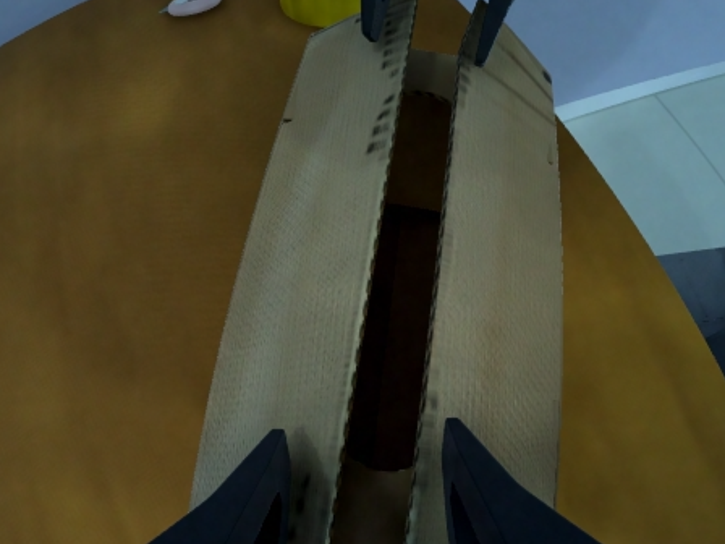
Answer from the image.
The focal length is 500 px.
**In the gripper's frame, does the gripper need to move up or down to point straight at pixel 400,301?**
Down.

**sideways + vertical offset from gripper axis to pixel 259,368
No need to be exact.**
Left: 0.03 m; up: 0.00 m.

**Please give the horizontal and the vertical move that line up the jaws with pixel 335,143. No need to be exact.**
Left: 0.01 m; up: 0.05 m.

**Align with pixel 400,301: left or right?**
Right.

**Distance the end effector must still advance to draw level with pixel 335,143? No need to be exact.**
0.08 m.

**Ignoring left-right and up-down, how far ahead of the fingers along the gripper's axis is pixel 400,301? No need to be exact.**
0.19 m.

